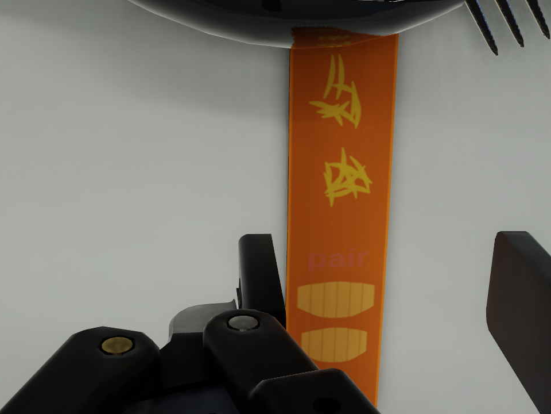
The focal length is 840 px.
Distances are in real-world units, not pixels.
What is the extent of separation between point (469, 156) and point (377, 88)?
0.105ft

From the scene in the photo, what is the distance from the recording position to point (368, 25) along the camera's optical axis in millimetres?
163

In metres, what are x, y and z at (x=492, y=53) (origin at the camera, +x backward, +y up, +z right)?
(-0.211, 0.038, 0.054)

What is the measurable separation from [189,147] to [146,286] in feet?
0.135

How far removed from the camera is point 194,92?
20.9 centimetres

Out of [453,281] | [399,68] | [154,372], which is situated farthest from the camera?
[453,281]

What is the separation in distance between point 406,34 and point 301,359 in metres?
0.117

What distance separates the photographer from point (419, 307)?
235 millimetres

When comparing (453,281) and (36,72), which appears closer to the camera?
(36,72)

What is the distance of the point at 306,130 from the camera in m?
0.211

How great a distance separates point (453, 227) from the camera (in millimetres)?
227

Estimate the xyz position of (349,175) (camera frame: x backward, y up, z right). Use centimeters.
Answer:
(-21.4, 0.8, 1.9)

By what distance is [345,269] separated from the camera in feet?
0.732

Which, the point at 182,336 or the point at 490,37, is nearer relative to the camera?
the point at 182,336

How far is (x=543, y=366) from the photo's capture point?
5.74 inches

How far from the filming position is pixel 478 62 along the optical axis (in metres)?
0.212

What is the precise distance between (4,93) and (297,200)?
3.10 inches
